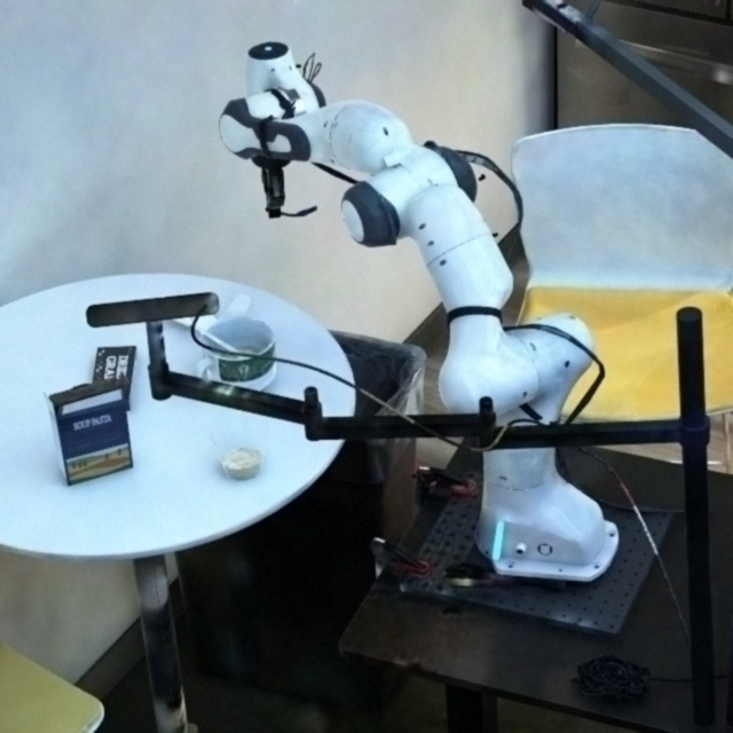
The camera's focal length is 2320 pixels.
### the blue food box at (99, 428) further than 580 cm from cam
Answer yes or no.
no

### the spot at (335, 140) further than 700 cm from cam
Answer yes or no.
no

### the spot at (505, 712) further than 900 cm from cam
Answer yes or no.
no

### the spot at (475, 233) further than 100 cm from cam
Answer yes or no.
yes

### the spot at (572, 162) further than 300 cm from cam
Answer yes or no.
yes

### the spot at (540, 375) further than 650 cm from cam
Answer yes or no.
no

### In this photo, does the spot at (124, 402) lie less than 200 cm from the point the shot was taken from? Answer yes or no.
no

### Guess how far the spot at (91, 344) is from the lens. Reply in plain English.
It's roughly 393 cm from the lens.

